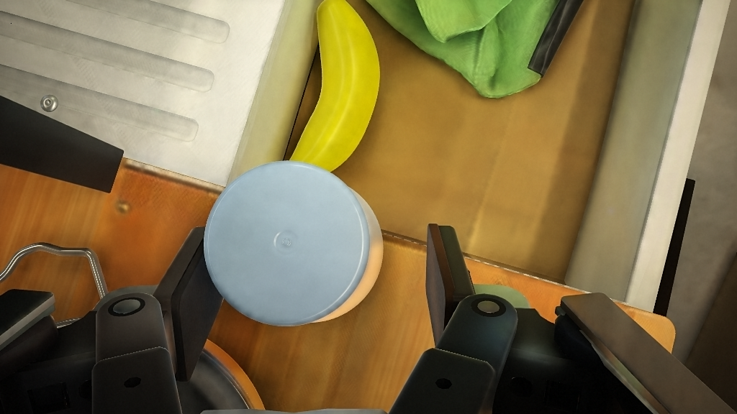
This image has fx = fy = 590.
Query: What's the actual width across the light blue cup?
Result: 4 centimetres
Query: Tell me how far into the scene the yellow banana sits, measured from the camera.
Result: 28 centimetres
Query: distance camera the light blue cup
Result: 13 centimetres
